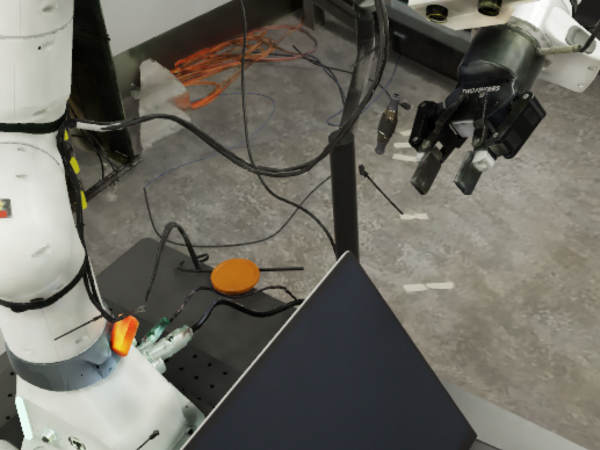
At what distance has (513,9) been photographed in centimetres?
95.0

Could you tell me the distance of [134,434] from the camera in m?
1.100

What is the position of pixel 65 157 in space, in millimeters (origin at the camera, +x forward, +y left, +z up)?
(1016, 234, 68)

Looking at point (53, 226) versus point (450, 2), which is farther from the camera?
point (450, 2)

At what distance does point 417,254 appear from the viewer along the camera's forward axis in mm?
2675

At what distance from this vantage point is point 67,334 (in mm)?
1063

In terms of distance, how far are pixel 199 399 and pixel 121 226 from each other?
1648 millimetres

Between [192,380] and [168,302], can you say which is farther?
[168,302]

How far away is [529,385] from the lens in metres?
2.323

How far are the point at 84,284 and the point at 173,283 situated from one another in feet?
1.244

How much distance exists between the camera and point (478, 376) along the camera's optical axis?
7.720 ft

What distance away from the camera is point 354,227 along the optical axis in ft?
4.064

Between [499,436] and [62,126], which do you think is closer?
[62,126]

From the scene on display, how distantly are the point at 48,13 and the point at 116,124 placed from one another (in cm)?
17.7

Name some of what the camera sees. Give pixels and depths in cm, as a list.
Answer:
- round orange lid (233,281): 141.0 cm

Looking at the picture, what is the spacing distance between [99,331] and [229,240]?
65.53 inches

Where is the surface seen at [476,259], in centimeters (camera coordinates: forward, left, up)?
(264.7, -45.7, -8.9)

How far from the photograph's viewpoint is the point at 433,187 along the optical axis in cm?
287.9
